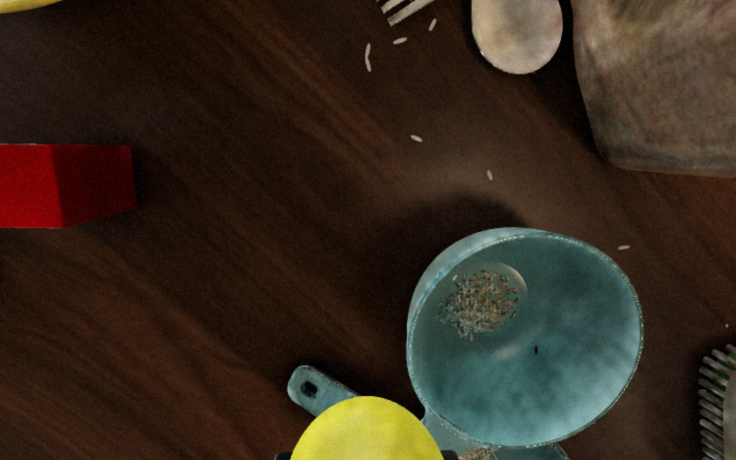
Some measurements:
- Give the 3D distance separating the red block near 73,192 and the spoon near 512,3.
[1] 38 cm [2] 20 cm
- [2] 20 cm
- Give the 3D distance separating the large teal scoop near 533,371 and the jar near 658,104.
[1] 13 cm [2] 9 cm
- [1] 13 cm
- Give the 3D distance separating the spot at 121,104 and the spot at 461,206.
[1] 17 cm [2] 11 cm
- [1] 17 cm
- Give the 3D distance separating the spot at 155,391 and the spot at 578,297.
[1] 22 cm [2] 4 cm [3] 12 cm [4] 7 cm
- [1] 22 cm
- Give the 3D distance separating the spot at 231,103 and the spot at 527,426.
[1] 8 cm [2] 5 cm [3] 13 cm [4] 20 cm
- [4] 20 cm
- From the camera, how far is the large teal scoop near 533,371?
[1] 22 cm [2] 46 cm [3] 5 cm [4] 10 cm
- [1] 22 cm
- How much distance separates the camera from the spoon near 512,3?
[1] 10 cm [2] 20 cm [3] 7 cm [4] 14 cm
- [2] 20 cm
